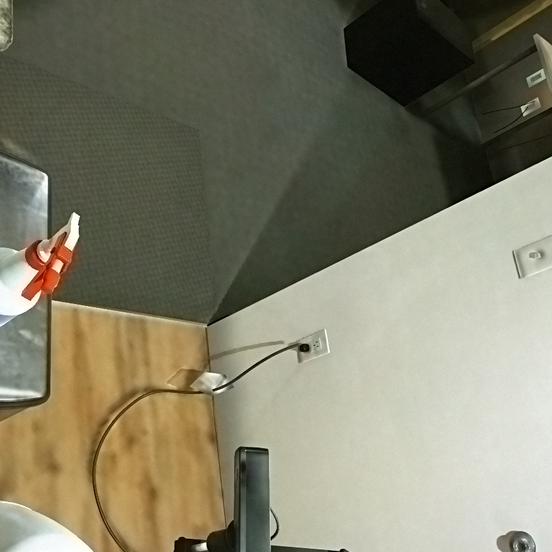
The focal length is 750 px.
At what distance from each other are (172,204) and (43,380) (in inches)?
53.77

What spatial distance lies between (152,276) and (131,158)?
1.403ft

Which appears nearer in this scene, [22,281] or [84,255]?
[22,281]

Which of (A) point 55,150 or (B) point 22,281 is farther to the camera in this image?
(A) point 55,150

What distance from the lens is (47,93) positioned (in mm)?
2360

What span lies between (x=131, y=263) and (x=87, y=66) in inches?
28.17

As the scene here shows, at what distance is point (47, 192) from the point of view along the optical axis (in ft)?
4.67

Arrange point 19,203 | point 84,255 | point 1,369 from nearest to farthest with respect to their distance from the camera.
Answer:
point 1,369 → point 19,203 → point 84,255

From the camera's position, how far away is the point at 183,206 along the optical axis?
260.9 centimetres

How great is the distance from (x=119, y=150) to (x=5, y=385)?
1401mm

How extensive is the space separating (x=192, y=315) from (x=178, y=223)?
1.094 feet

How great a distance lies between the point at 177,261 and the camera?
2497mm

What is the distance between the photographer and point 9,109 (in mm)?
2234

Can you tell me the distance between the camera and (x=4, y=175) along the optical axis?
1.37 metres

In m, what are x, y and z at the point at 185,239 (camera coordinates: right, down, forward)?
(-0.310, -0.126, 2.560)

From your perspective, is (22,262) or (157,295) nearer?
(22,262)

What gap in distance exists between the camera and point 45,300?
52.68 inches

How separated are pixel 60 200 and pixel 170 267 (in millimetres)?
425

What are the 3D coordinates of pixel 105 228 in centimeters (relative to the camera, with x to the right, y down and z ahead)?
(-53.5, -14.8, 232.9)

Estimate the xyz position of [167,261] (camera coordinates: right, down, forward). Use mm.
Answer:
(-359, -48, 2465)

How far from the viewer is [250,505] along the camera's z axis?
748 mm

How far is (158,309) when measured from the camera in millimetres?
2365

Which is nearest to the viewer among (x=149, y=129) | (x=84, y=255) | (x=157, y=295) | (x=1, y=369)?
(x=1, y=369)
